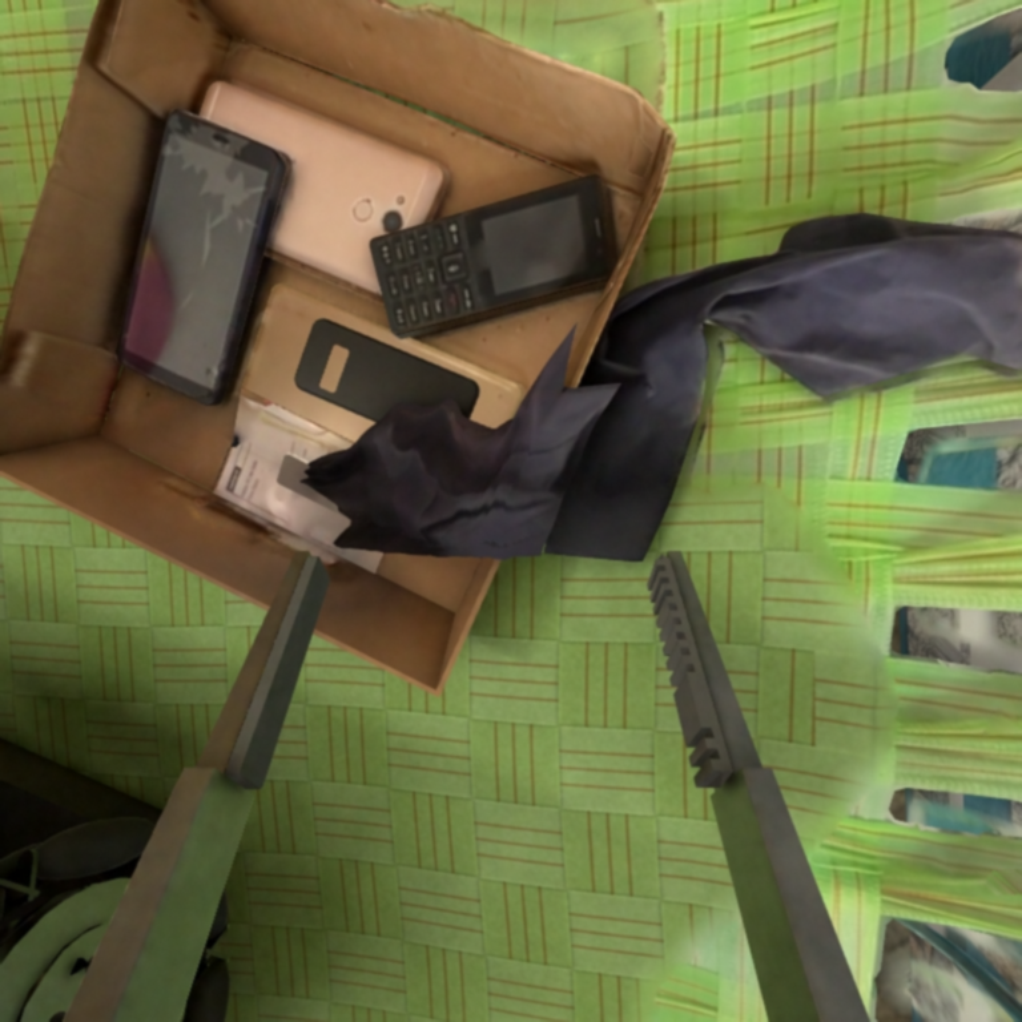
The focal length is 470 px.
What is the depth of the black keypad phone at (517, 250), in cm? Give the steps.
Actual span ≈ 13.4 cm
Opposite edges: (379, 287), (606, 228)
Apparent span = √((606 - 379)² + (287 - 228)²) = 235 px
Distance = focal length × actual span / apparent span = 470 × 13.4 / 235 = 26.8 cm
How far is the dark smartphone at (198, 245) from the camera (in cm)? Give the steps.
Actual span ≈ 15.6 cm
Opposite edges: (161, 384), (230, 130)
Apparent span = √((230 - 161)² + (384 - 130)²) = 263 px
Distance = focal length × actual span / apparent span = 470 × 15.6 / 263 = 27.9 cm
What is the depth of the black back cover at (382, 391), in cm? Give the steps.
Actual span ≈ 4.6 cm
Opposite edges: (371, 420), (400, 349)
Apparent span = √((400 - 371)² + (420 - 349)²) = 77 px
Distance = focal length × actual span / apparent span = 470 × 4.6 / 77 = 28.1 cm
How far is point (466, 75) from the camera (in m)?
0.248
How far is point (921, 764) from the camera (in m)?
0.265
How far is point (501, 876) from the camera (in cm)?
32.7
